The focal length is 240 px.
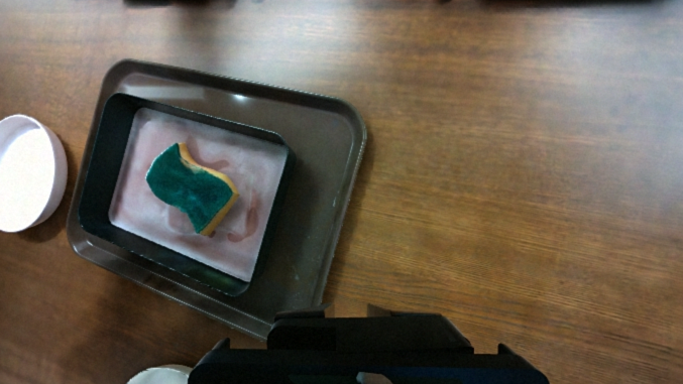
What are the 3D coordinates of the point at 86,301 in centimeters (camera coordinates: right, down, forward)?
(-39.2, 17.0, 36.0)

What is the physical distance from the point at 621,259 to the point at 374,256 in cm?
22.8

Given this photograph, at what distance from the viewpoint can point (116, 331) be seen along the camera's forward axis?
0.34 meters

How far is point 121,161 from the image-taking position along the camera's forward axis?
1.108 feet

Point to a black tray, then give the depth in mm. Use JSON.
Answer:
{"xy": [133, 131], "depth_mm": 339}

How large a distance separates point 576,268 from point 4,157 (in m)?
0.84

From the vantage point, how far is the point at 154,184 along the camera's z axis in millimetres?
304

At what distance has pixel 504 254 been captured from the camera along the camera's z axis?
242 mm

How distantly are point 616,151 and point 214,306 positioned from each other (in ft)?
1.53

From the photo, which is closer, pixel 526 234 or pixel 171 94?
pixel 526 234

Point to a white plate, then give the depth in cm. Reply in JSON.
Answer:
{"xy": [7, 184], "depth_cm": 40.8}

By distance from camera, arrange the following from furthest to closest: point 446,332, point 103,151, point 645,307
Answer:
point 103,151, point 645,307, point 446,332

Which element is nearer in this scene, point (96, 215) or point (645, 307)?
point (645, 307)

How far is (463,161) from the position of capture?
25.6cm

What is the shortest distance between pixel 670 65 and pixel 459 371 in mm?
352

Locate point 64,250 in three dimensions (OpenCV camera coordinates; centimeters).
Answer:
(-44.2, 9.4, 37.6)

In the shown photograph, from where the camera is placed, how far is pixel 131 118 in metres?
0.34

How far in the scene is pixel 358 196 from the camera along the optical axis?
279 millimetres

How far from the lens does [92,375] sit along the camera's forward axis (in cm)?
34.9
